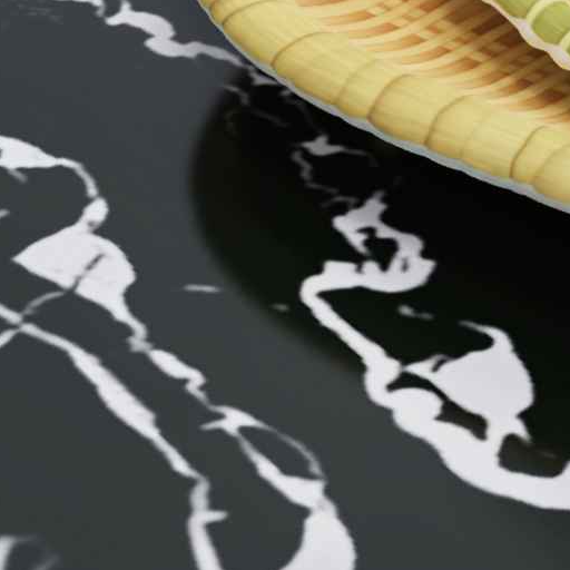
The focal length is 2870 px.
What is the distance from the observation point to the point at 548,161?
1.274ft

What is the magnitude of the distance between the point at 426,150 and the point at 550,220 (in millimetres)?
32

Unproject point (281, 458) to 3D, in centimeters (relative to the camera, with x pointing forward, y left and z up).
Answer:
(37.9, 0.1, -2.3)

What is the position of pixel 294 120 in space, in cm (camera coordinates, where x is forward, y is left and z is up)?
(44.3, -0.1, 2.5)

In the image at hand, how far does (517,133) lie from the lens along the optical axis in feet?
1.286

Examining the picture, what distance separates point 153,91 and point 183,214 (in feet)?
0.110

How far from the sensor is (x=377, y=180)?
0.430 meters

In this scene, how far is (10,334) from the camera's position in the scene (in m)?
0.400

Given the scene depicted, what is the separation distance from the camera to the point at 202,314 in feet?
1.324

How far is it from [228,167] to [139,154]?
0.046ft

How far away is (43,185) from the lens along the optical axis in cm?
42.9

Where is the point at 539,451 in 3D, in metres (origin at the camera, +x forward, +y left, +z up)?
(0.380, -0.034, -0.022)

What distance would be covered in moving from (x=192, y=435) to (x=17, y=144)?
7.5 centimetres

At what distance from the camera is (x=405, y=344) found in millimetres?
398

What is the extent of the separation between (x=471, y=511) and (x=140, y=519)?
43 mm

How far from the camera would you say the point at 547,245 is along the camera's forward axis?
1.368ft

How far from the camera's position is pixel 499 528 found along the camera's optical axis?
36.8 cm
